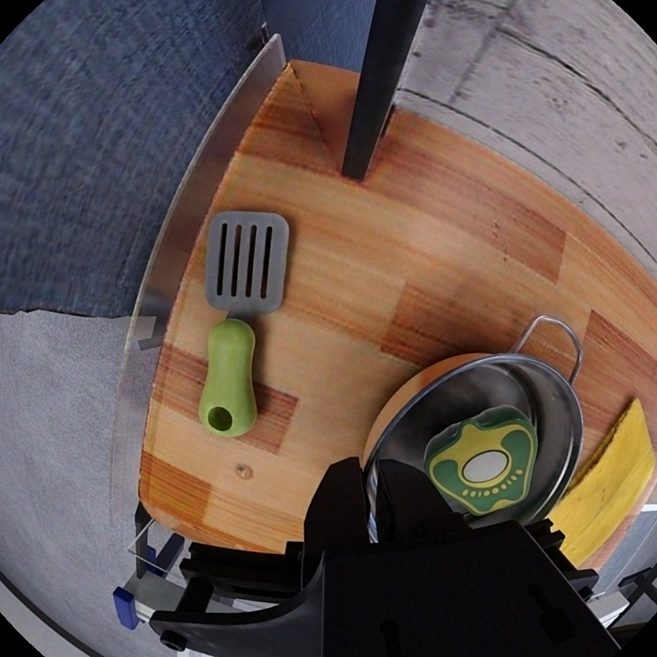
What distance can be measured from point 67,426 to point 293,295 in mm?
1084

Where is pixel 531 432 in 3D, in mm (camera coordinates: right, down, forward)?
(77, 39, 90)

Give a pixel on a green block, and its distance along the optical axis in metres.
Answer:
(480, 479), 0.103 metres

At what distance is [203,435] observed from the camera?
0.12 m

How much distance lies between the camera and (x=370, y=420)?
0.12m

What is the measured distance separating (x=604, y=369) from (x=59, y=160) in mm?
268

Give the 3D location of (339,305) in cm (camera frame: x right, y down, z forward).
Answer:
(0.4, -0.9, 11.9)

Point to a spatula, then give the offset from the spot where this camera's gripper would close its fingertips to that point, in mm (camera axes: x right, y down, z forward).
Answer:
(237, 338), offset (-47, -54, 9)

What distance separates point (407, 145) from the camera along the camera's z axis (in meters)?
0.11

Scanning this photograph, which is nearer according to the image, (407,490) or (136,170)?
(407,490)

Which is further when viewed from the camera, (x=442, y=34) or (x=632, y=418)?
(x=632, y=418)

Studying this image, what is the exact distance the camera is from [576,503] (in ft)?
0.39

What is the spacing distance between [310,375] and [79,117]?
0.446ft

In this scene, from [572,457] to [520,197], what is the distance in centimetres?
12.3

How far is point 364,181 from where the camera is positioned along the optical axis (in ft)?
0.38

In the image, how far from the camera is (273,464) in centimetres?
12.5

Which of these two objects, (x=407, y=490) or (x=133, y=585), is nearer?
(x=407, y=490)

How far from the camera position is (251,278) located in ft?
0.39

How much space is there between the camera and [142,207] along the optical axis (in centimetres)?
11.4
